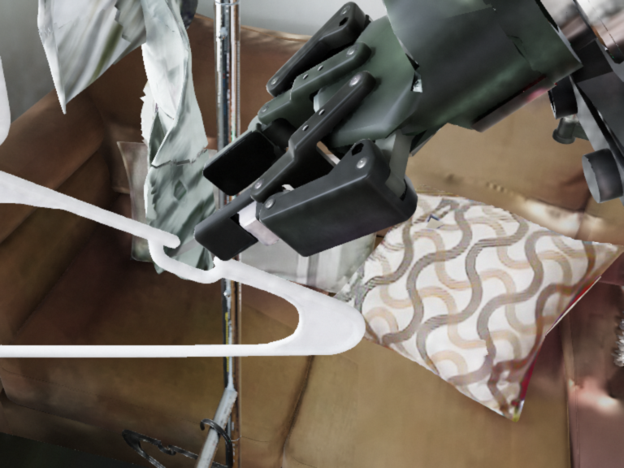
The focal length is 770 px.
Question: How much farther into the scene does the wavy patterned cushion @ (479, 266) lie than the black plastic hanger @ (136, 443)?
Answer: 35.4 centimeters

Question: Now determine: the metal clothes stand @ (226, 130) or the white plastic hanger @ (338, 318), which is farther from the camera?
Answer: The metal clothes stand

Question: Is the point at (135, 187) in front of the point at (461, 58), as seen from the camera? Reply YES or NO.
Answer: NO

Question: Distance, the point at (344, 54) to the point at (135, 187)?
Answer: 154.9 centimeters

Question: The point at (543, 101) and the point at (149, 67): which one is nearer to the camera?
Answer: The point at (149, 67)

Question: Give an estimate of the distance between the white plastic hanger @ (338, 318) and the black plastic hanger @ (136, 443).
Answer: 90.8 centimeters

Question: Report the depth value at the point at (345, 311).
Answer: 43.6 centimeters

